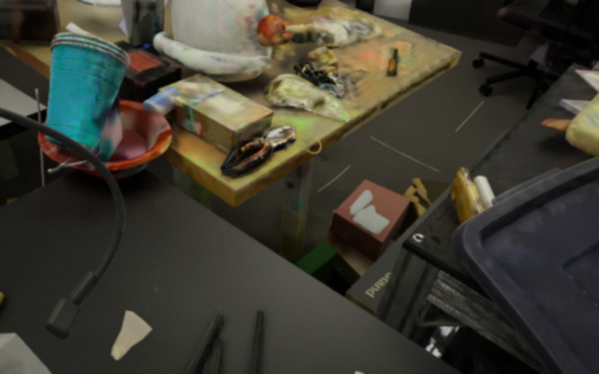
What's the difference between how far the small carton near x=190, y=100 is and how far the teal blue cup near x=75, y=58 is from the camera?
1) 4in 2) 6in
2)
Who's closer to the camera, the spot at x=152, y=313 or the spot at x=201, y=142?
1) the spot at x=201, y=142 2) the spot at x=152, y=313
2)
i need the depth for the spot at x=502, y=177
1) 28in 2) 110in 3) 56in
1)
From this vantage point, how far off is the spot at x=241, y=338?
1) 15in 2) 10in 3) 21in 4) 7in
3)
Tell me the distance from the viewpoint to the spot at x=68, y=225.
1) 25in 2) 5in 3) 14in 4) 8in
1)
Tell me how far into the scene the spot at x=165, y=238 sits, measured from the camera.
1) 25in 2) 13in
1)
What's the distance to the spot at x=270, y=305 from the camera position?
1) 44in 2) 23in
2)
